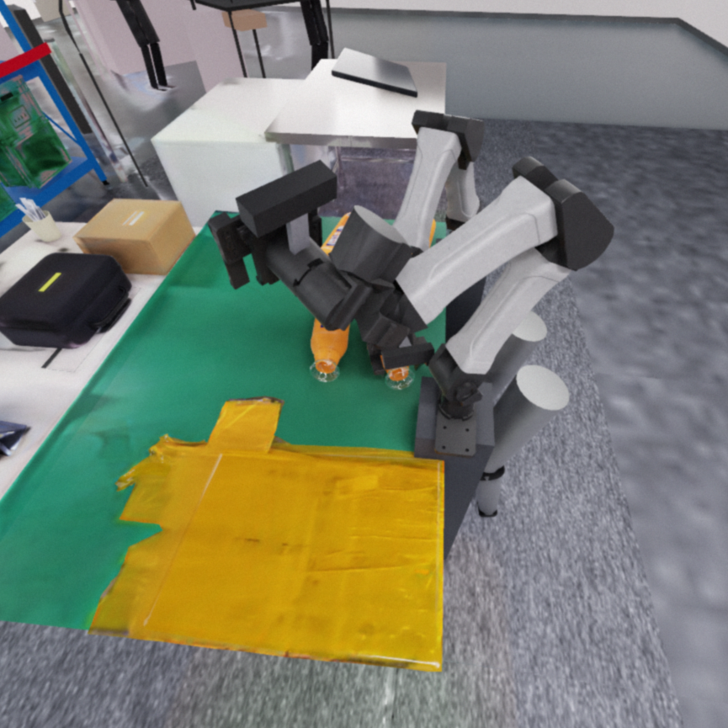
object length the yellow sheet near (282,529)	0.566 metres
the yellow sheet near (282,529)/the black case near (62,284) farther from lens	the black case
